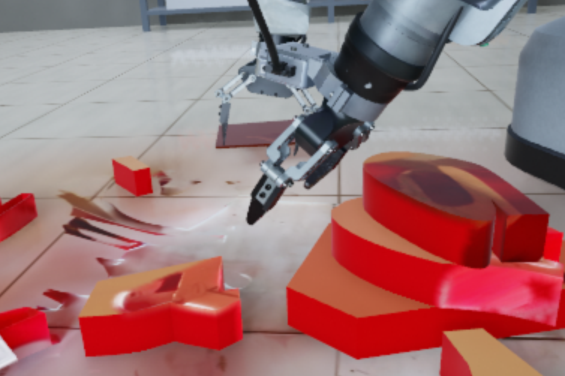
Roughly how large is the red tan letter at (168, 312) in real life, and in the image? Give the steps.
Real size ~ 15.9 cm
Endpoints: (81, 331), (239, 298)
Size in the image = sqrt((239 - 81)**2 + (331 - 298)**2) = 161 px
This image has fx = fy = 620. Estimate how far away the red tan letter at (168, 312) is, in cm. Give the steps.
Depth = focal length * real size / size in the image = 620 * 15.9 / 161 = 61.2 cm
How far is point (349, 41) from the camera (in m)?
0.461
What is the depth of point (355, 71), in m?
0.464
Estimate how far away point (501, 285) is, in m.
0.555
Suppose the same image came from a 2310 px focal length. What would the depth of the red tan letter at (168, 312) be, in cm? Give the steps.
Depth = focal length * real size / size in the image = 2310 * 15.9 / 161 = 228.1 cm
